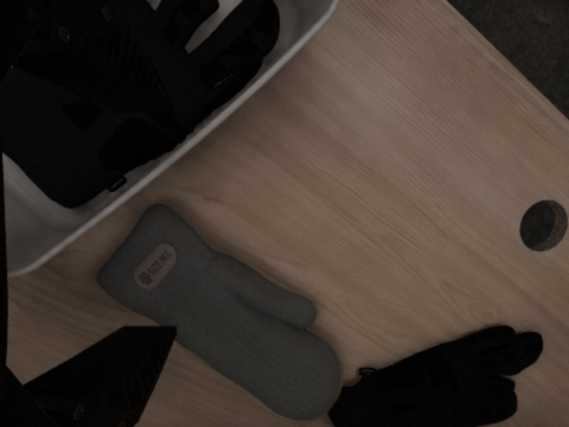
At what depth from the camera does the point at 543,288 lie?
360 millimetres

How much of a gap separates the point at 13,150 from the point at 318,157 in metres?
0.224

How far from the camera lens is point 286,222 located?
0.321 m

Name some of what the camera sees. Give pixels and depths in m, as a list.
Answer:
- grey mitten (237, 297): 0.292 m

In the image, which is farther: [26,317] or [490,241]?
[490,241]

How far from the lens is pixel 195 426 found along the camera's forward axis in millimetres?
346

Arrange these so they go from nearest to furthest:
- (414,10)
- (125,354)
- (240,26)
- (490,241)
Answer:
(125,354) → (240,26) → (414,10) → (490,241)

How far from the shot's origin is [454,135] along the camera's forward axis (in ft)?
1.059

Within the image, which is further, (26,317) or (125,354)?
(26,317)

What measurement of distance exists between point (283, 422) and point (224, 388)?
0.068 m

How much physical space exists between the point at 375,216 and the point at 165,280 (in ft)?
0.598

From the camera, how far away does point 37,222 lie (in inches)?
11.23

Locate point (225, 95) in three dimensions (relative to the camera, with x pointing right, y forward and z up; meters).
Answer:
(-0.043, 0.278, 0.087)

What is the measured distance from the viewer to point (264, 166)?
31.0cm

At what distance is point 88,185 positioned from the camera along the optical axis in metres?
0.279

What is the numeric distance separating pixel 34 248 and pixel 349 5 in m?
0.292

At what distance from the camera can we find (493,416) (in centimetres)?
35.9

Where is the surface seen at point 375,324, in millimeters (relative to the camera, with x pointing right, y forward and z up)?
(85, 347, -103)
